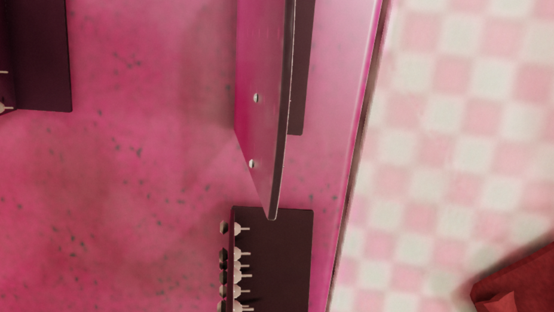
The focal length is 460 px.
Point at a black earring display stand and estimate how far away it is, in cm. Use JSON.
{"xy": [277, 61], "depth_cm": 8.5}
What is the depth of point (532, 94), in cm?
17.5
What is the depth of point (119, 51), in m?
0.19
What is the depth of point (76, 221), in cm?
21.4
